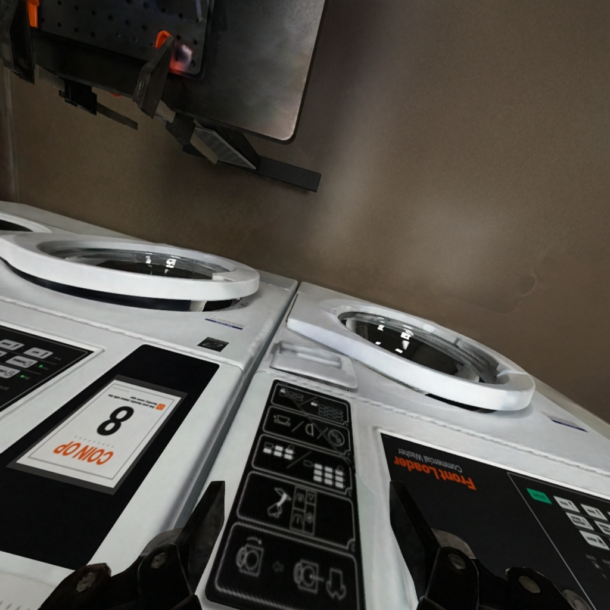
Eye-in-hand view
[request] Find the depth of the spot at pixel 394,264. Report lengths in centimetres. Answer in JSON.
[reply] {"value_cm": 114}
[request] Find the depth of the washer door at 456,364. Report lengths in centimetres. Answer in JSON.
[reply] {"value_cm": 65}
[request] Find the depth of the washer detergent drawer at 289,352. Report lengths in centimetres. Answer in JSON.
[reply] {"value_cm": 41}
[request] Find the depth of the spot at pixel 130,429. Report lengths in centimetres. Answer in JSON.
[reply] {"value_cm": 22}
[request] Find the depth of the spot at pixel 230,51. Report lengths in centimetres. Answer in JSON.
[reply] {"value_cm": 35}
